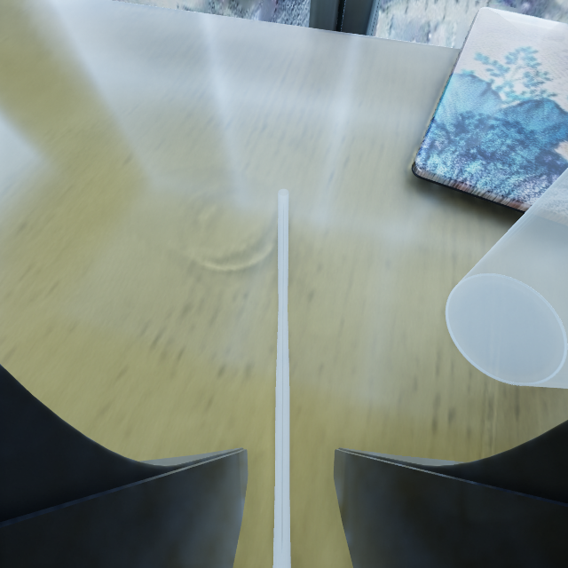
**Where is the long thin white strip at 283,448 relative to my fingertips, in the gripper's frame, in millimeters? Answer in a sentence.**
The hand-frame displacement from the fingertips to the long thin white strip at 283,448 is 2 mm to the left, 15 mm down and 21 mm forward.

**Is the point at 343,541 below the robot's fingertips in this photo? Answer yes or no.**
Yes.

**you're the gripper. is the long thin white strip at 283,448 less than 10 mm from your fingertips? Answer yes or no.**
no

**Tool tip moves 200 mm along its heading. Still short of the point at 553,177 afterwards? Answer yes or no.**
no

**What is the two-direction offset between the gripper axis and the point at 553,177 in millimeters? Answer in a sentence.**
The lateral and vertical move bringing the gripper in line with the point at 553,177 is 160 mm to the right and 103 mm up.

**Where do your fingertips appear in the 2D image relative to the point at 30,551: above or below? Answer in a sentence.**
The fingertips appear above the point at 30,551 in the 2D image.

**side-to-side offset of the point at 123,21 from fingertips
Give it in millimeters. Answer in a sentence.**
Lining my fingers up with the point at 123,21 takes a sideways move of 159 mm to the left.

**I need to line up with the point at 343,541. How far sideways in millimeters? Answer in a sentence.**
The arm's lateral step to align the jaws with the point at 343,541 is 21 mm to the right.

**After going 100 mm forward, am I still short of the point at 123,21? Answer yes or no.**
yes

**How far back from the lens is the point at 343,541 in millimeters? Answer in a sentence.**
From the viewpoint of this photo, the point at 343,541 is 109 mm away.

